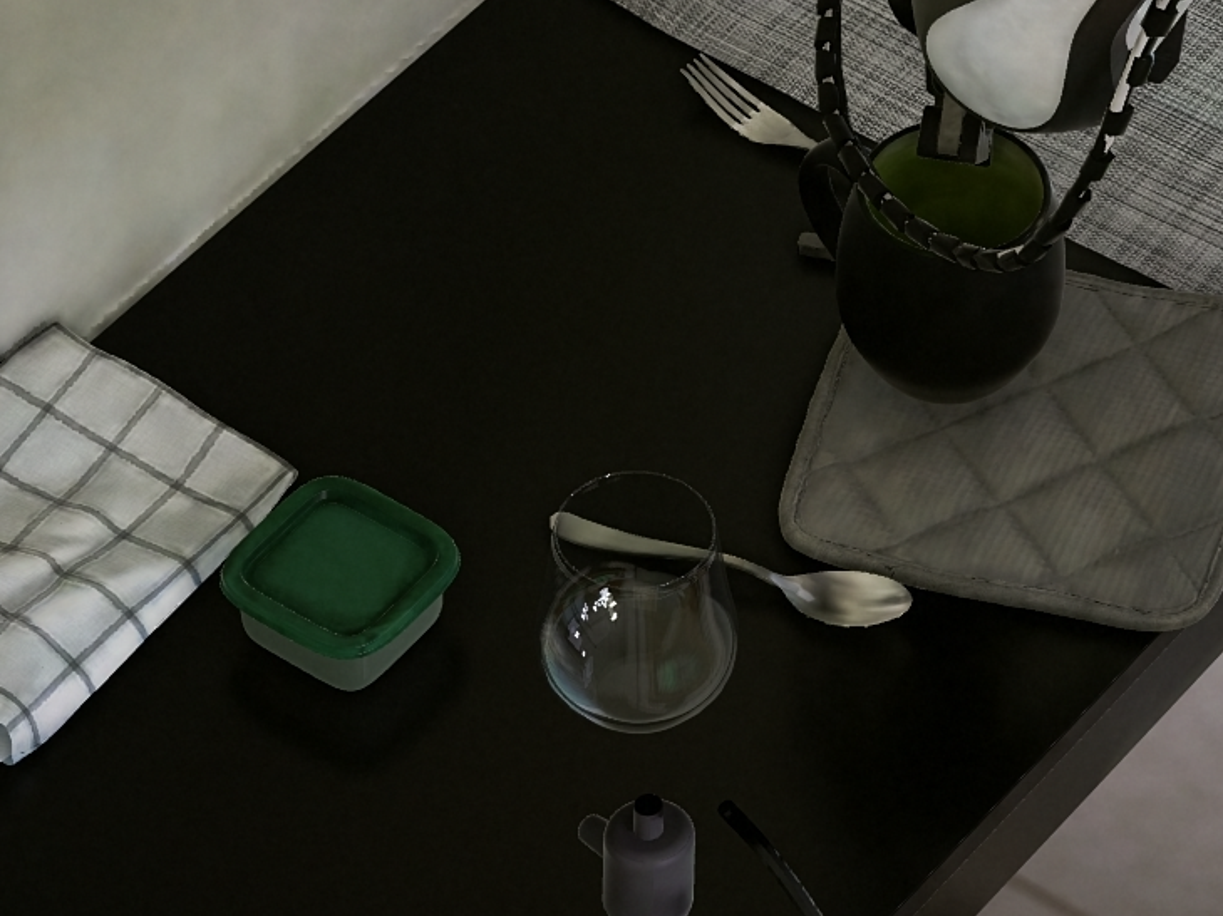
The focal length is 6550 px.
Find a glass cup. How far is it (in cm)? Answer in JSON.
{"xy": [664, 615], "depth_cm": 281.6}
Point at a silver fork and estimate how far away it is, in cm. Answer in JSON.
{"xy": [756, 131], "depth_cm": 315.6}
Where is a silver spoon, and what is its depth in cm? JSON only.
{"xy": [866, 598], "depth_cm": 294.2}
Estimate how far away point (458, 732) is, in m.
2.89
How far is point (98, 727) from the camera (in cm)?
288.8
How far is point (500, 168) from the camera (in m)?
3.14
